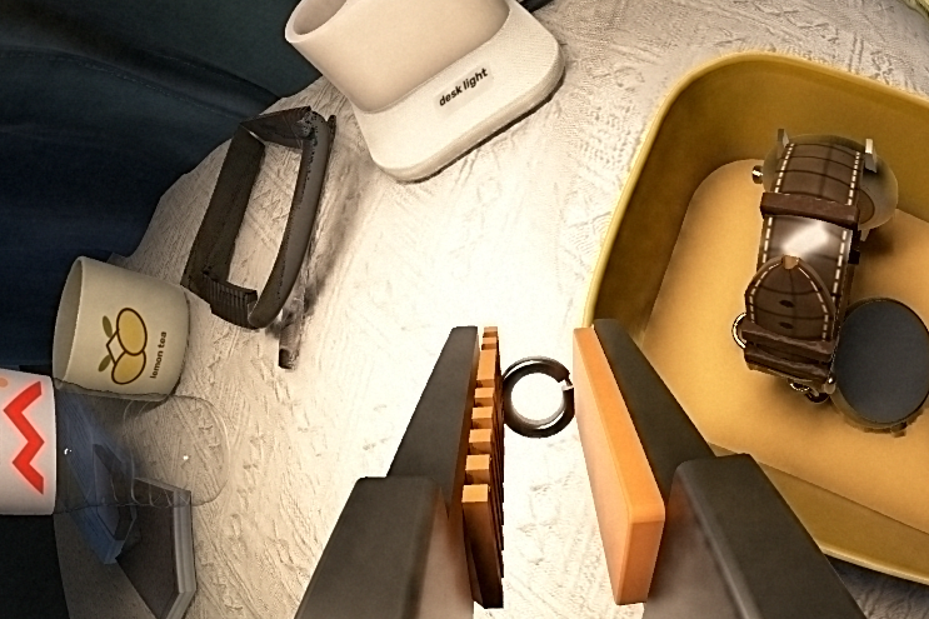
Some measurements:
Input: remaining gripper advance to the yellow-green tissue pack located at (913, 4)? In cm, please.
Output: About 10.2 centimeters.
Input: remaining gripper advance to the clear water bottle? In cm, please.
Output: About 3.0 centimeters.
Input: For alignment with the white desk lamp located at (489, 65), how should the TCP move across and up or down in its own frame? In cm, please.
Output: Move the gripper 1.3 centimeters to the left and 7.3 centimeters up.
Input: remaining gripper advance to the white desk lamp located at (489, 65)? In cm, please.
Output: About 15.4 centimeters.
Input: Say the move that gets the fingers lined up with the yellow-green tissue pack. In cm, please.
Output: 18.2 centimeters to the right and 13.1 centimeters up.
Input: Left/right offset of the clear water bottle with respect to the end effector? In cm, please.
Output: Approximately 19.8 centimeters to the left.
